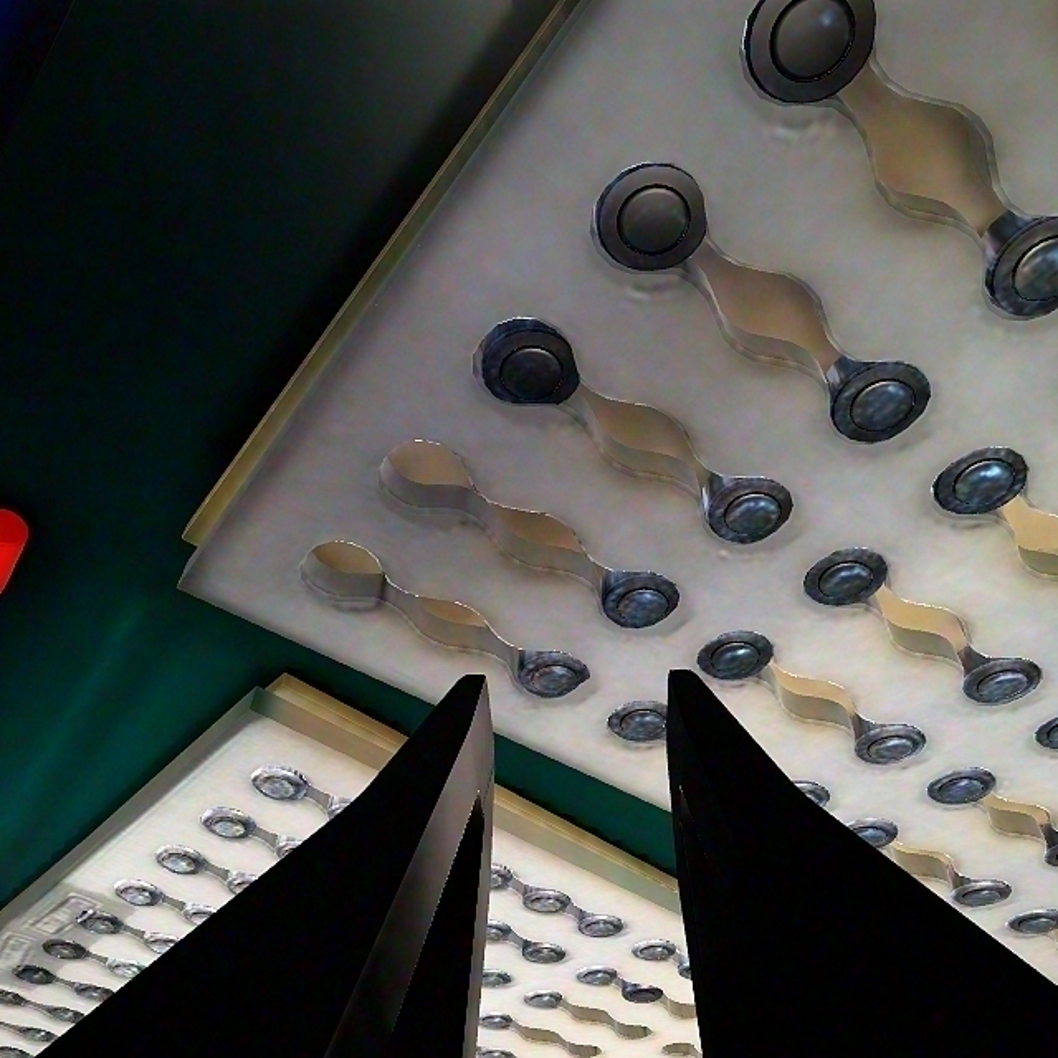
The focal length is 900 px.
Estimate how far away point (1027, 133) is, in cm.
9.1
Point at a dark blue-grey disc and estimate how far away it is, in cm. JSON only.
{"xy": [890, 395], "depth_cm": 11.2}
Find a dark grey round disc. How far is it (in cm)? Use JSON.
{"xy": [748, 521], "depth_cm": 12.5}
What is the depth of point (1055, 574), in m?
0.13
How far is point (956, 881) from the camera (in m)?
0.20
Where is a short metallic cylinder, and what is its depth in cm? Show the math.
Position in the image: (630, 605)
Opposite edges: (602, 597), (677, 603)
Apparent size = sqrt((677 - 602)^2 + (603 - 597)^2) = 75 px
Actual size: about 1.1 cm
Depth = focal length * actual size / apparent size = 900 * 1.1 / 75 = 13.2 cm
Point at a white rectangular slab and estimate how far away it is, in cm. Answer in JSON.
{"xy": [43, 943], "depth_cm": 24.8}
